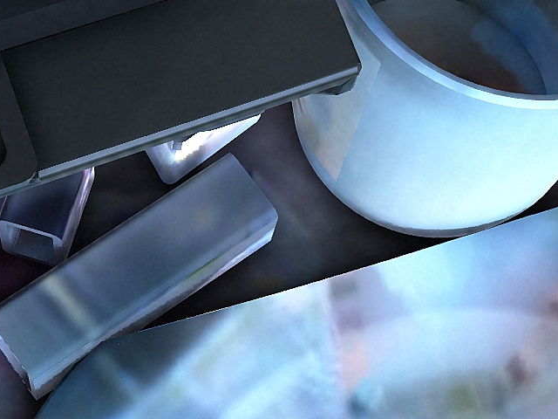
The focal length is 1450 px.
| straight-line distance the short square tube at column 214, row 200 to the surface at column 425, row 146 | 5.2 centimeters |
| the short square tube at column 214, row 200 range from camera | 30.5 centimeters |
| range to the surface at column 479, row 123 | 26.1 centimeters |
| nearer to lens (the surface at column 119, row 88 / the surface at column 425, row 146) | the surface at column 119, row 88 |
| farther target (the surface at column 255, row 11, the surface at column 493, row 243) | the surface at column 493, row 243 |
